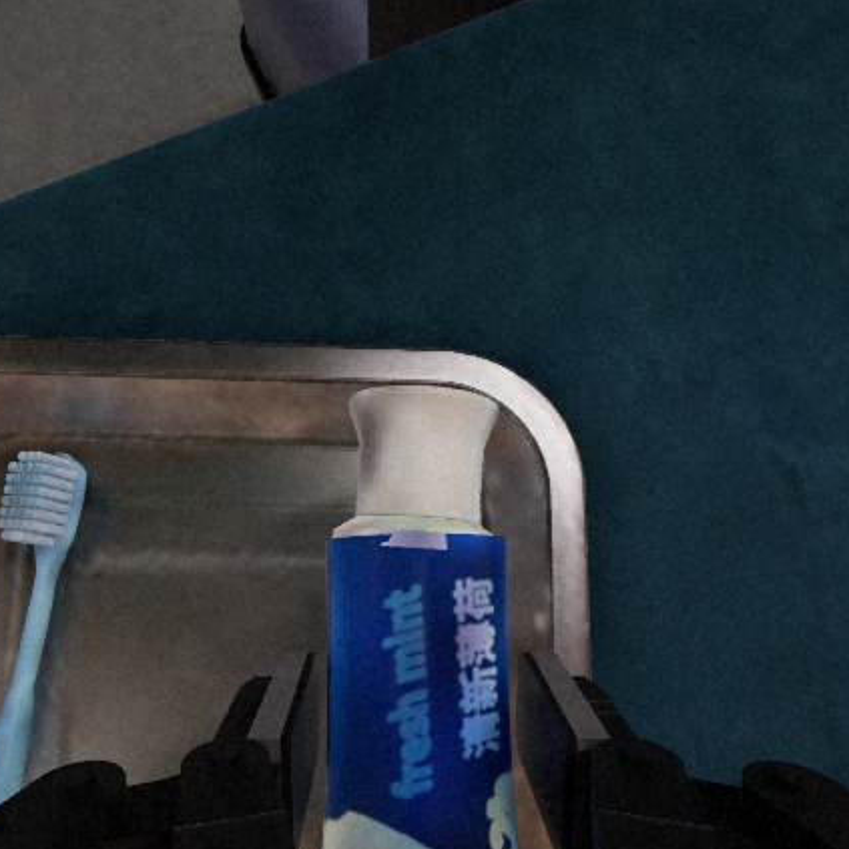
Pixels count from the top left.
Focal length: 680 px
Is the robot's tool lined up with the light blue toothbrush at (53, 530), allowing 40 mm of error?

no

In gripper-forward terms, how far away is the light blue toothbrush at (53, 530) from the tips? Tell me briefly.

Approx. 41 mm.

